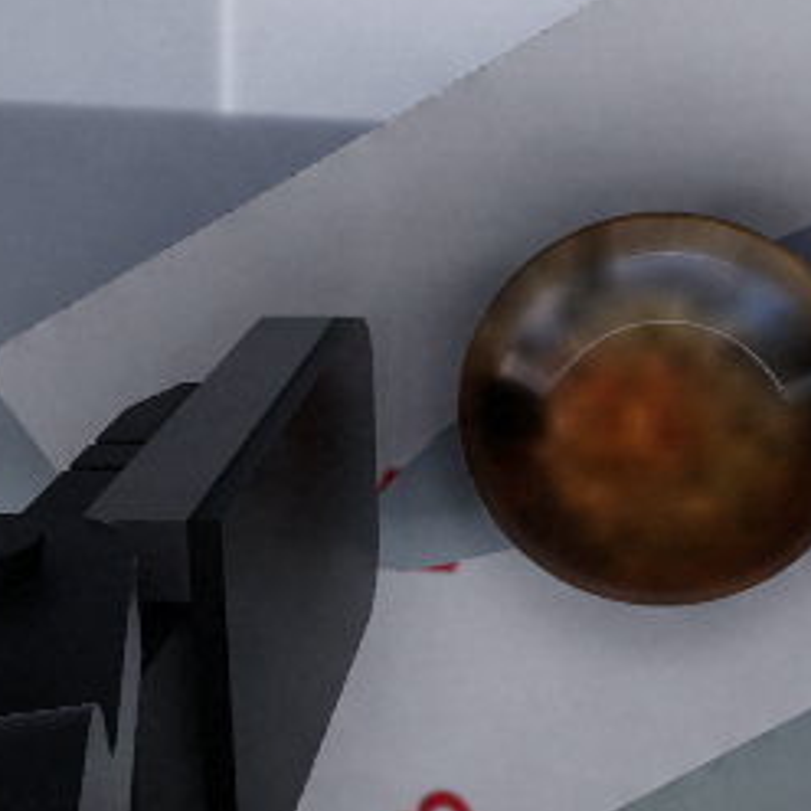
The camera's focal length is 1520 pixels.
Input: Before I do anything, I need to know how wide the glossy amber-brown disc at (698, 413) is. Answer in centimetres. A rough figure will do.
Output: ~3 cm
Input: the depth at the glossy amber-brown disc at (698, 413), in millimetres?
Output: ~106 mm
